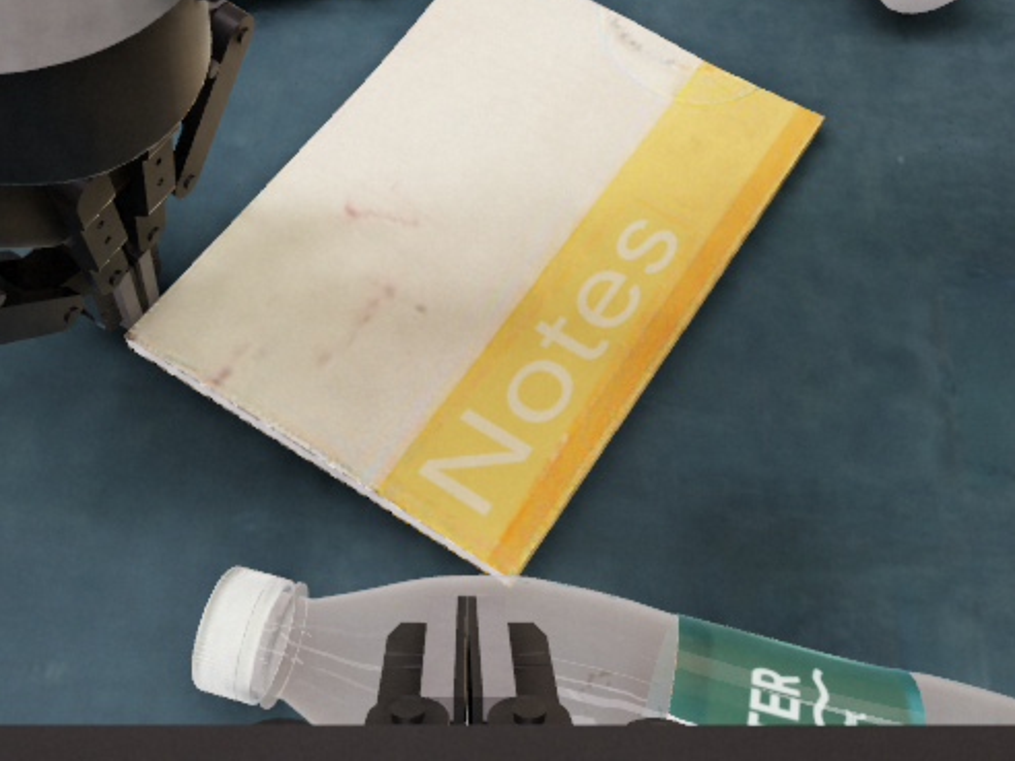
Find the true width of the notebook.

5.7 inches

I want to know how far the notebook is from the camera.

15.8 inches

